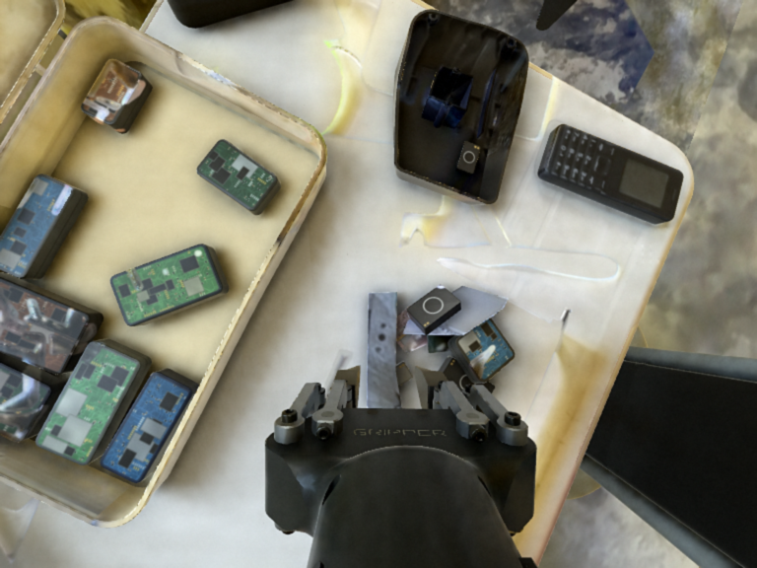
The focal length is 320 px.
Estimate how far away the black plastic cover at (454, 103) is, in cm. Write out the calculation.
Actual size ≈ 13.6 cm
Edges: (431, 190), (476, 22)
Apparent size = √((476 - 431)² + (190 - 22)²) = 174 px
Depth = focal length · actual size / apparent size = 320 · 13.6 / 174 = 25.0 cm
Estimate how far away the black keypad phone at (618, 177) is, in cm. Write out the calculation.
Actual size ≈ 12.2 cm
Edges: (545, 148), (678, 202)
Apparent size = √((678 - 545)² + (202 - 148)²) = 144 px
Depth = focal length · actual size / apparent size = 320 · 12.2 / 144 = 27.1 cm
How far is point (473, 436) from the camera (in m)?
0.109
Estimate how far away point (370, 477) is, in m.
0.076
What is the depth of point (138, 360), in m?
0.231
